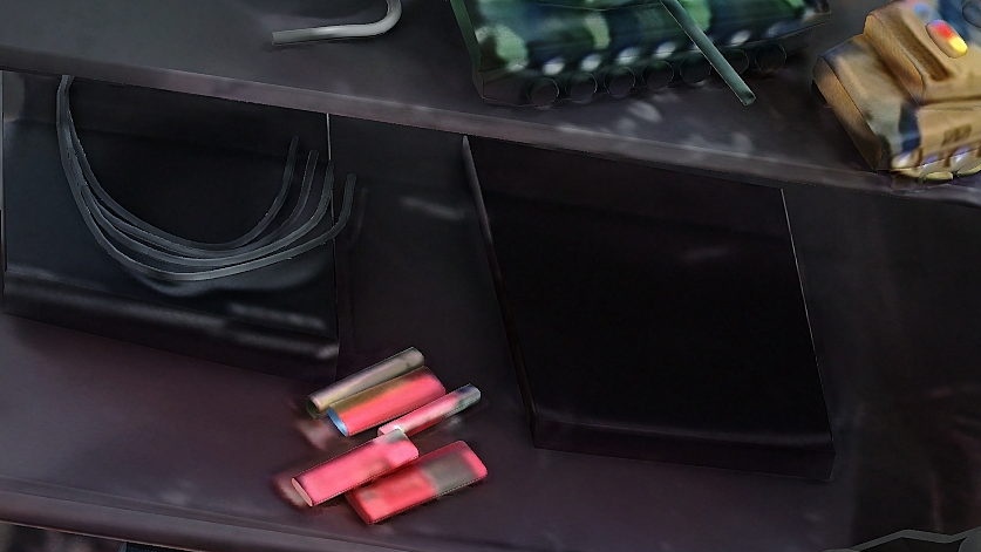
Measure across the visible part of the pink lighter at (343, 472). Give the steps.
Actual size ≈ 7.8 cm
Endpoints: (299, 493), (411, 441)
Apparent size = √((411 - 299)² + (493 - 441)²) = 123 px
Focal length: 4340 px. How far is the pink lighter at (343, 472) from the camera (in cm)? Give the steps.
Depth = focal length · actual size / apparent size = 4340 · 7.8 / 123 = 275.2 cm
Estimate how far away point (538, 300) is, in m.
2.727
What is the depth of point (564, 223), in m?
2.780
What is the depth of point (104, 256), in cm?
267.6
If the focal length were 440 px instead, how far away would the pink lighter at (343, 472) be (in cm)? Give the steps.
Depth = focal length · actual size / apparent size = 440 · 7.8 / 123 = 27.9 cm
